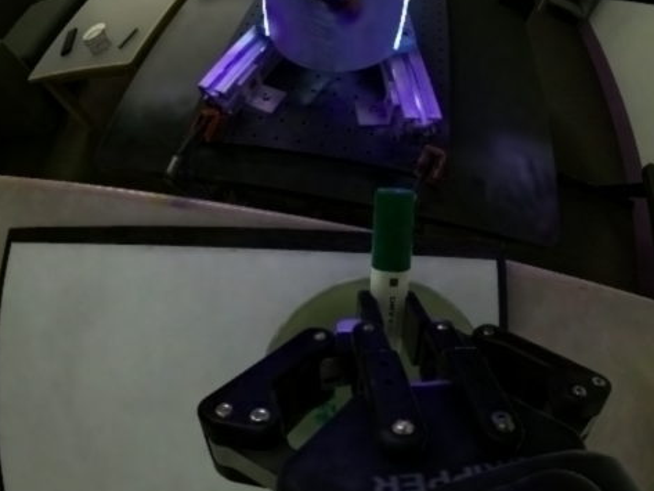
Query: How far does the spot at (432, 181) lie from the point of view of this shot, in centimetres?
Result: 34.5 centimetres
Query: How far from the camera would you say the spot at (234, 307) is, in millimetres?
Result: 282 millimetres
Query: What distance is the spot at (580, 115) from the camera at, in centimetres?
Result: 130.4 centimetres
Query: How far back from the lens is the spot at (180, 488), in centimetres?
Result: 23.2 centimetres
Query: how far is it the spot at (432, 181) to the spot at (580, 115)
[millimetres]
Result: 1622 millimetres
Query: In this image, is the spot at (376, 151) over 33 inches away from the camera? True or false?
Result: false
